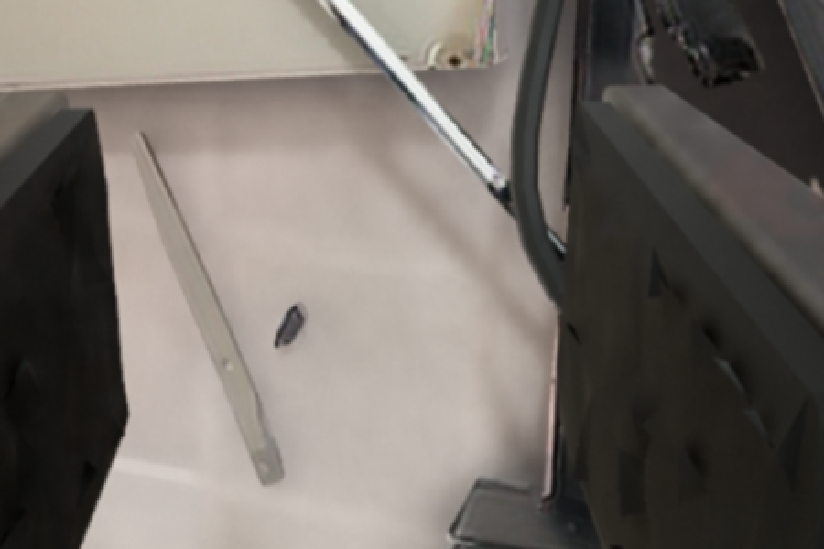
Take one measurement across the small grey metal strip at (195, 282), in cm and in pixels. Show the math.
Physical size ≈ 5.9 cm
Edge pixels: (133, 131), (277, 482)
Apparent size = √((277 - 133)² + (482 - 131)²) = 379 px
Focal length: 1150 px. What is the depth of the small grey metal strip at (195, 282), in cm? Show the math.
Depth = focal length × physical size / apparent size = 1150 × 5.9 / 379 = 17.9 cm
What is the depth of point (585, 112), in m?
0.073
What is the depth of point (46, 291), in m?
0.063
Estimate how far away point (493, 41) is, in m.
0.140
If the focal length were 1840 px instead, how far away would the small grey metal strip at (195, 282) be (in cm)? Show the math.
Depth = focal length × physical size / apparent size = 1840 × 5.9 / 379 = 28.6 cm
